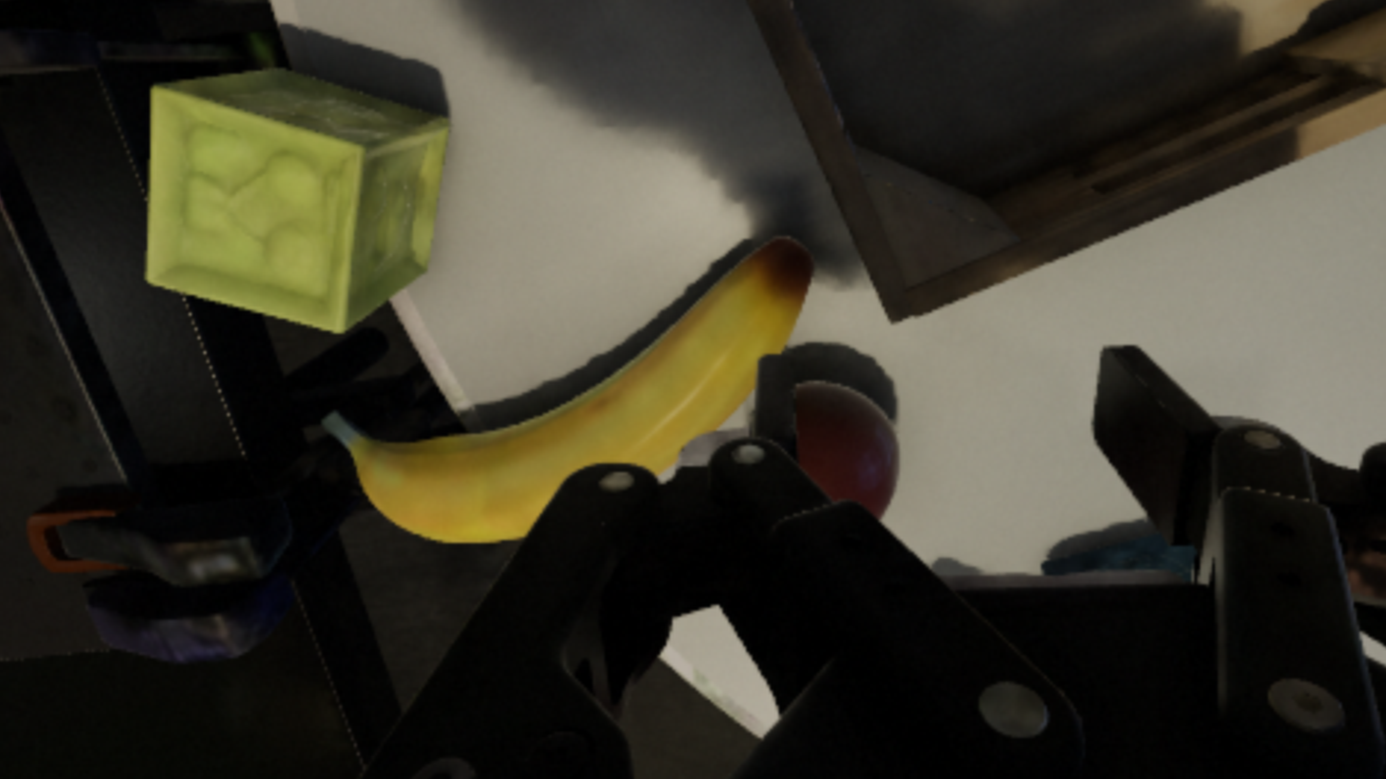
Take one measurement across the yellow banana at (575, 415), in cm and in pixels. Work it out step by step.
Physical size ≈ 15.1 cm
Edge pixels: (369, 497), (792, 330)
Apparent size = √((792 − 369)² + (497 − 330)²) = 455 px
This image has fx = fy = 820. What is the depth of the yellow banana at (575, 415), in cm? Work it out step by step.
Distance = focal length × physical size ÷ apparent size = 820 × 15.1 ÷ 455 = 27.2 cm
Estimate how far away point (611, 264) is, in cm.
27.2
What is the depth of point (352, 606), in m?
0.40
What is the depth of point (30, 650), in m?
0.36
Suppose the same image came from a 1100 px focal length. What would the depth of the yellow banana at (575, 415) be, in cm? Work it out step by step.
Distance = focal length × physical size ÷ apparent size = 1100 × 15.1 ÷ 455 = 36.5 cm
